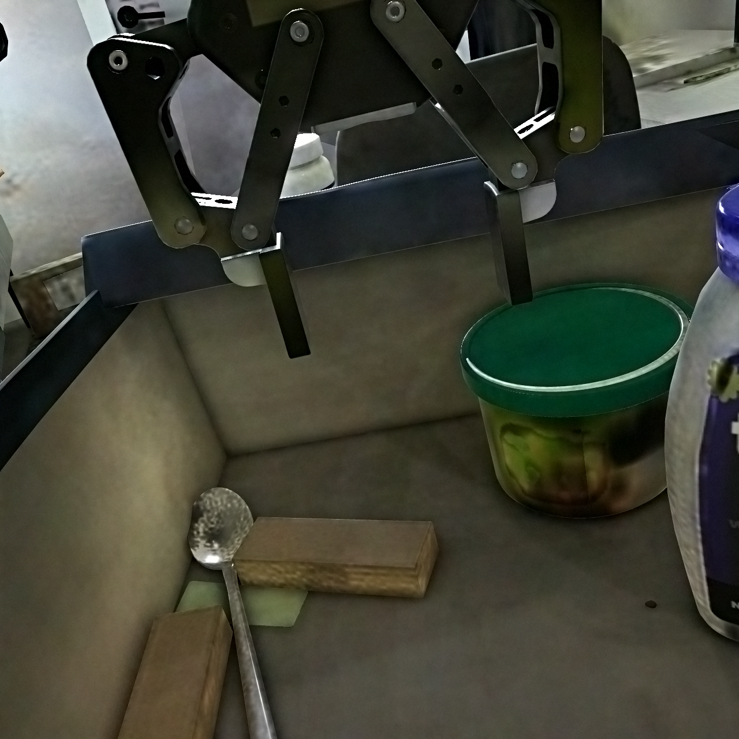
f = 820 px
What is the depth value of the metal spoon @ [212, 512]? A rough figure will do. Answer: 0.36 metres
Estimate the real-world distance between the metal spoon @ [212, 512] and the wooden block @ [306, 547]. A rough figure will do. Answer: 0.07 metres
The spot at pixel [475, 281] vs the wooden block @ [306, 547], which is nearer the lens? Answer: the wooden block @ [306, 547]
What's the camera's distance to the spot at pixel [170, 495]? A rough figure will do. Answer: 0.34 metres
Which is farther from the spot the photo was taken from, the spot at pixel [626, 609] or the spot at pixel [735, 697]? Answer: the spot at pixel [626, 609]
depth from camera for the spot at pixel [718, 462]
A rough figure will do. Answer: 0.21 metres
